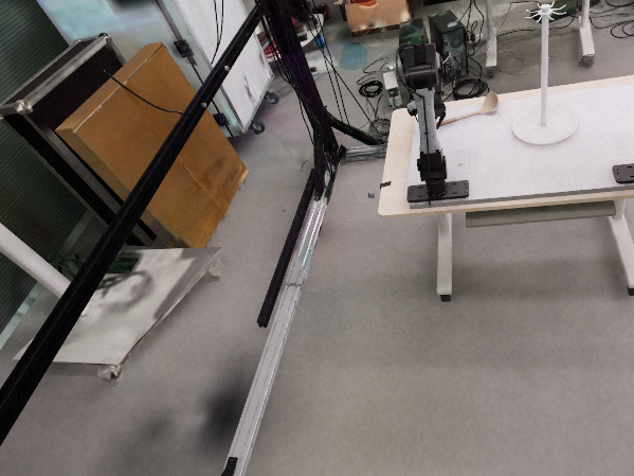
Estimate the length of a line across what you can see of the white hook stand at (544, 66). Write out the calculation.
Actual size ≈ 44.9 cm
Endpoints: (544, 4), (544, 146)
Size in pixels = 146 - 4 = 142 px
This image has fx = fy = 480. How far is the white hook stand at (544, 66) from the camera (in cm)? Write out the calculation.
Depth = focal length × actual size / size in pixels = 480 × 44.9 / 142 = 151.8 cm
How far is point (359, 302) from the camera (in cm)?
212.0
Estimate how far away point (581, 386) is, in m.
1.641
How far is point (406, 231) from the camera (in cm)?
233.7
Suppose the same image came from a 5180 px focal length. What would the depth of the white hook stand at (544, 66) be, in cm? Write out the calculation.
Depth = focal length × actual size / size in pixels = 5180 × 44.9 / 142 = 1637.9 cm
